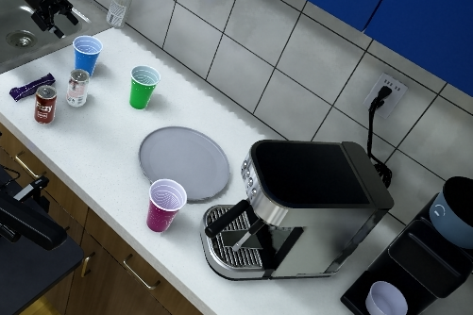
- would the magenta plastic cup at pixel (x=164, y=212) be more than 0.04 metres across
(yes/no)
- Yes.
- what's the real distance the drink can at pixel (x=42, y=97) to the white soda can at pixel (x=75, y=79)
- Approximately 0.12 metres.
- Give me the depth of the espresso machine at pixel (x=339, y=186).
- Approximately 1.09 metres.
